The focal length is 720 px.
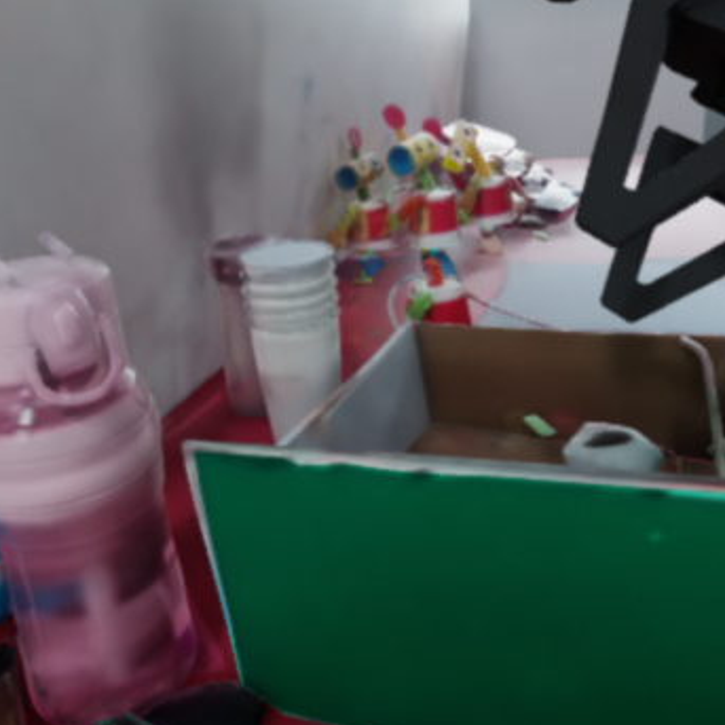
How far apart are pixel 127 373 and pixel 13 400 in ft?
0.182

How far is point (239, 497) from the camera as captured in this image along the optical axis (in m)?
0.322

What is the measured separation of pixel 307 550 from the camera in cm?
32.1

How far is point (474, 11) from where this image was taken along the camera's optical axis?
6.272ft

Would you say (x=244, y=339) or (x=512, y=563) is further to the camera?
(x=244, y=339)

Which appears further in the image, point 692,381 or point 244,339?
point 244,339

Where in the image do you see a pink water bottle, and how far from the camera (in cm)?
[96,556], 32.6 cm

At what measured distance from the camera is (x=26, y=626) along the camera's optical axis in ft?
1.118

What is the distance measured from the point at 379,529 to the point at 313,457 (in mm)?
40

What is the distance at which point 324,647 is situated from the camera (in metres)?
0.341

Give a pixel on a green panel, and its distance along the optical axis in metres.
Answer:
(457, 601), 0.309 metres

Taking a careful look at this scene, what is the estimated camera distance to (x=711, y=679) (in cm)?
29.0

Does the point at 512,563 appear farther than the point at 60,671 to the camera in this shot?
No

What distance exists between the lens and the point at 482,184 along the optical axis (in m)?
1.080

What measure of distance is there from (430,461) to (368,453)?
0.084 ft

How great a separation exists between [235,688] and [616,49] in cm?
191.5

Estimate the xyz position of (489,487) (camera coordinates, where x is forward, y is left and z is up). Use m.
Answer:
(0.283, -0.047, -0.047)

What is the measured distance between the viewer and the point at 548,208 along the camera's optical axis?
1192 millimetres

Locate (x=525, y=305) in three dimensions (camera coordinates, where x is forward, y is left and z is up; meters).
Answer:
(0.885, -0.191, 0.070)
